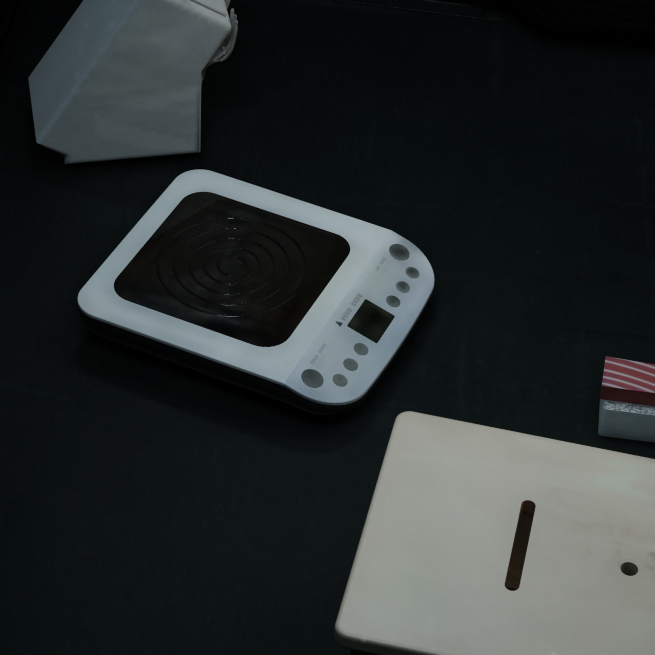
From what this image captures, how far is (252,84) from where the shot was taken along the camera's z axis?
1.419m

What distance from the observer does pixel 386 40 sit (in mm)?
1467

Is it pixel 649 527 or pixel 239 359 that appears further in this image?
pixel 239 359

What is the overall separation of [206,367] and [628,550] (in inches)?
12.01

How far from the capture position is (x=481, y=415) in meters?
1.188

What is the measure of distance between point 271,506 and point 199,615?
0.284 ft

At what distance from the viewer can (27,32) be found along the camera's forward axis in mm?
1453

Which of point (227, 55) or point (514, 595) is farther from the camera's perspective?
point (227, 55)

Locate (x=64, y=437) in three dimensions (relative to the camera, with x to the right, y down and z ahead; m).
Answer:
(-0.149, 0.062, 1.160)

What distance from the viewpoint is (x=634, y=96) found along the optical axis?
56.28 inches

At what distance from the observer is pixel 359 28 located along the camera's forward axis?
147.6 cm

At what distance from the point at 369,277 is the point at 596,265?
0.160 metres

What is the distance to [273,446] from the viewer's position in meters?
1.162

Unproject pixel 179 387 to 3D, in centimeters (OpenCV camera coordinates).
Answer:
(-8.7, 3.5, 119.4)

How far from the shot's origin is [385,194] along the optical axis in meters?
1.336

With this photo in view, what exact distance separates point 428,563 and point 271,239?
13.40 inches
